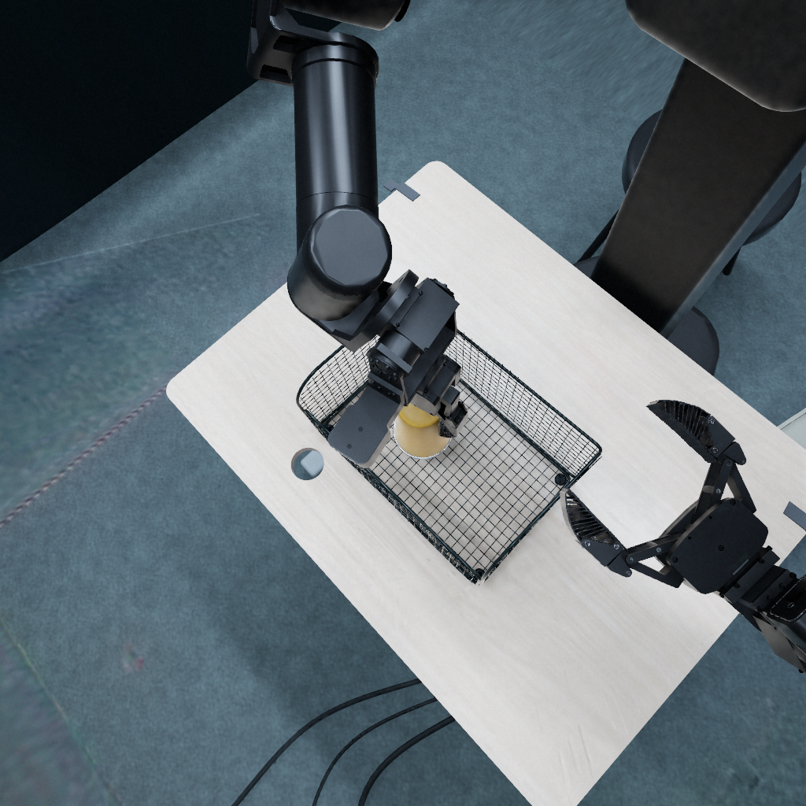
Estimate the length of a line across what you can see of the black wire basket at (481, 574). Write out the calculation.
Physical size ≈ 22.8 cm
Edge pixels: (410, 522), (531, 388)
Size in the image = √((531 - 410)² + (522 - 388)²) = 181 px
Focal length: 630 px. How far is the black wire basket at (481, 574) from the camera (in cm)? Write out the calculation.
Depth = focal length × physical size / size in the image = 630 × 22.8 / 181 = 79.4 cm
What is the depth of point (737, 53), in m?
0.430
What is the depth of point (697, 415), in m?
0.558
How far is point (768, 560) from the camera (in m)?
0.527
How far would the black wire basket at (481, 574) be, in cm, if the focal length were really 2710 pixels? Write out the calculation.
Depth = focal length × physical size / size in the image = 2710 × 22.8 / 181 = 341.4 cm
